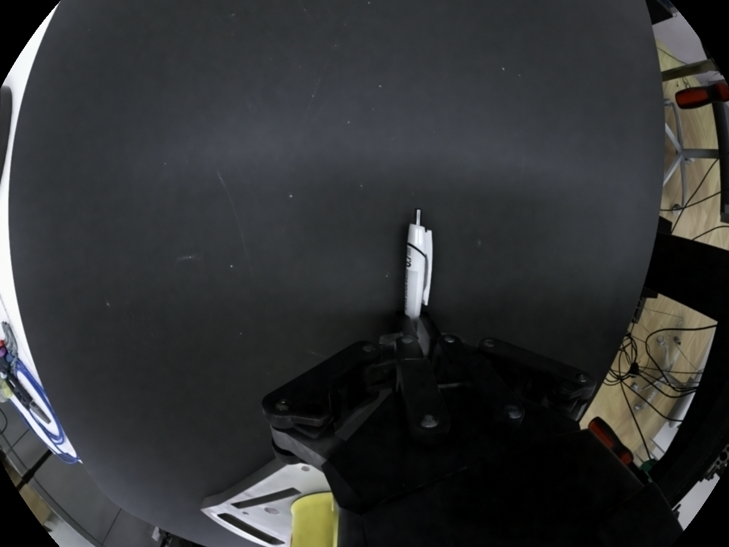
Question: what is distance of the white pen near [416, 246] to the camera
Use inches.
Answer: 5.9 in.

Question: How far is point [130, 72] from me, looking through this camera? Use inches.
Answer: 4.6 in.

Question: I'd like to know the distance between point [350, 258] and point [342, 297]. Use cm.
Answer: 2.4 cm.

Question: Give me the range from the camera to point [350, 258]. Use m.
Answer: 0.162 m.

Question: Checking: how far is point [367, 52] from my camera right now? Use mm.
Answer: 130 mm.

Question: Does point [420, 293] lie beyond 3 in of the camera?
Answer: Yes.

